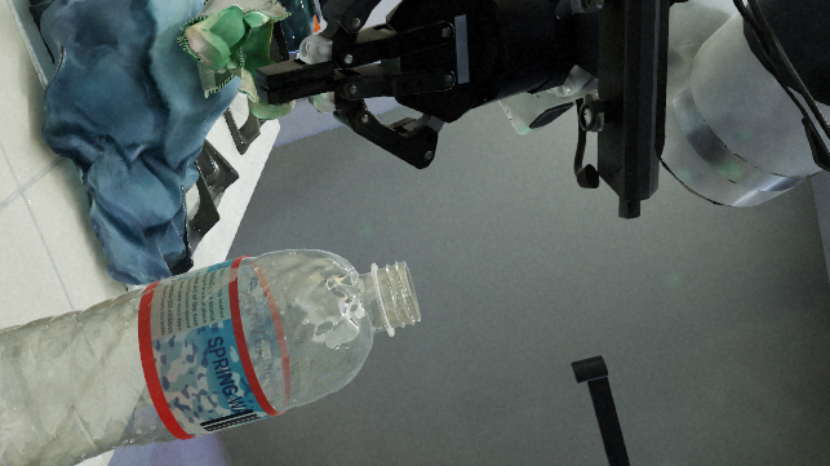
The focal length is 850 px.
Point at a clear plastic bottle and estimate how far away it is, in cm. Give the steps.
Location: (245, 338)
Endpoints: (151, 282), (195, 437)
Span in the image = sqrt((195 - 151)^2 + (437 - 282)^2) = 161 px
Physical span ≈ 6.2 cm
Distance = focal length * physical span / span in the image = 850 * 6.2 / 161 = 32.7 cm
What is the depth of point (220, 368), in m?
0.311
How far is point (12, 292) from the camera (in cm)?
42.3
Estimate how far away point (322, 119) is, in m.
2.077
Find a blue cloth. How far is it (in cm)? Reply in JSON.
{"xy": [105, 118], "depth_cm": 52.2}
